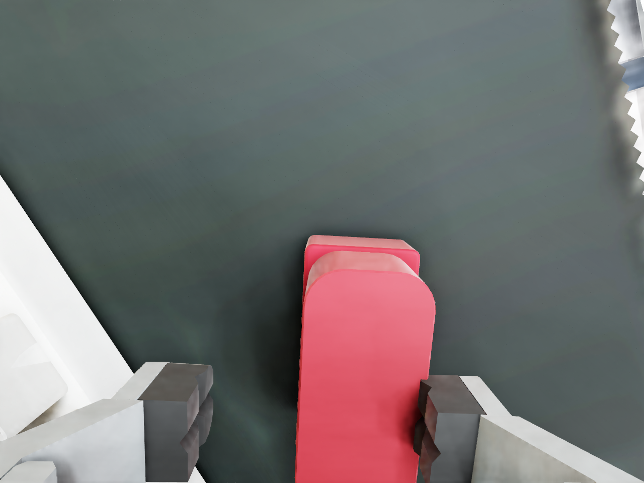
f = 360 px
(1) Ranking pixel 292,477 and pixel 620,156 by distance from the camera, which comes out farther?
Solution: Pixel 292,477
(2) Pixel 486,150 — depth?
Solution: ~11.1 cm
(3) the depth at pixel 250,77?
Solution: ~10.8 cm
